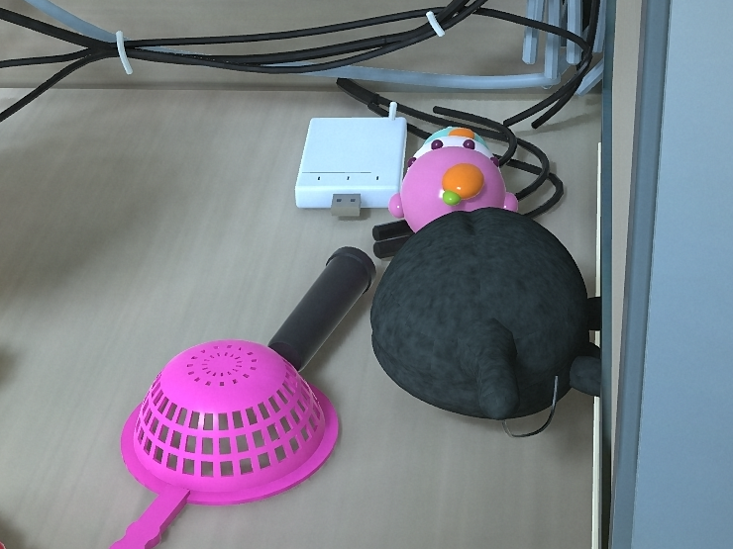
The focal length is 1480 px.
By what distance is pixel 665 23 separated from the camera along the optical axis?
0.259 meters

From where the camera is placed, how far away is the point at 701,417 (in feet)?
0.986

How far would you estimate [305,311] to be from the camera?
0.553 metres

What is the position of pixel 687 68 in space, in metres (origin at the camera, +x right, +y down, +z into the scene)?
(0.057, -0.036, 0.261)

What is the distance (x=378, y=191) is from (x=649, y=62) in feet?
1.266

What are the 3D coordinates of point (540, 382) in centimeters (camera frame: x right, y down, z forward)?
(5.7, 3.5, 48.5)

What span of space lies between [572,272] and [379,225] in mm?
138

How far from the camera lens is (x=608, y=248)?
54.3cm

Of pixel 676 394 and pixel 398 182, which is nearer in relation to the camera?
pixel 676 394

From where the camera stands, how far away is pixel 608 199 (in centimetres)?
57.5

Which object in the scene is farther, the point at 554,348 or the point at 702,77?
the point at 554,348

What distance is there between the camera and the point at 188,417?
49.0 centimetres

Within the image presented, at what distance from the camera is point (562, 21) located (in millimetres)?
709

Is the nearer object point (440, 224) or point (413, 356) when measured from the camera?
point (413, 356)

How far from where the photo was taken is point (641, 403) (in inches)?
11.92

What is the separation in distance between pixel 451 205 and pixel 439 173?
1.6 centimetres

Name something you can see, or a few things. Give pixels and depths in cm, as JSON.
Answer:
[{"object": "small white box", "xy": [364, 175], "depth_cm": 65.6}, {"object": "black tube", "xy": [302, 325], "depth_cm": 54.5}, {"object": "pink toy strainer", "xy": [217, 399], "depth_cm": 49.0}]

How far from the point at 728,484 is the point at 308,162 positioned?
385 mm
